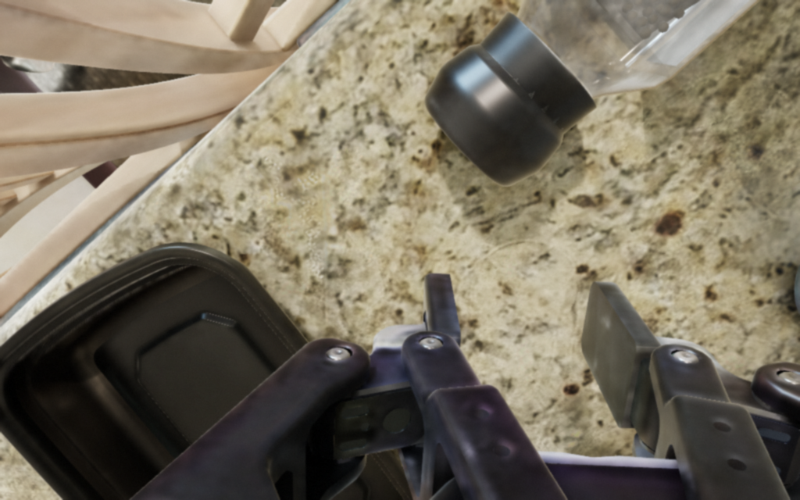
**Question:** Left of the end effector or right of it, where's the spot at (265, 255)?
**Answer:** For the spot at (265, 255), it's left.

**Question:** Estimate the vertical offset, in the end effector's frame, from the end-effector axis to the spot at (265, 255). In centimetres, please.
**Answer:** It's 2.6 cm down in the gripper's frame.

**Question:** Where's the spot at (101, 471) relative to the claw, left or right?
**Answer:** Hmm, left.

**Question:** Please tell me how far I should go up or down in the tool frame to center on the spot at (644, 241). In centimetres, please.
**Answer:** The gripper should go 1.5 cm down.

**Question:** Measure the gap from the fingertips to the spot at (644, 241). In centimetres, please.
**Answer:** That's about 12.3 cm.

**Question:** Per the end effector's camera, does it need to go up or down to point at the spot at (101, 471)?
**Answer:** The gripper should go down.

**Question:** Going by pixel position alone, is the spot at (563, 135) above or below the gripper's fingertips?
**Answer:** The spot at (563, 135) appears above the gripper's fingertips in the photo.

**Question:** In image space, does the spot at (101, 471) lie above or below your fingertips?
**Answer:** The spot at (101, 471) appears below the fingertips in the 2D image.

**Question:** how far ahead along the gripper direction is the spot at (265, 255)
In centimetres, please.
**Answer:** Around 10.6 cm forward.

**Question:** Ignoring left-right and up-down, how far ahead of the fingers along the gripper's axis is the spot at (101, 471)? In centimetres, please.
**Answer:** It's 8.2 cm.

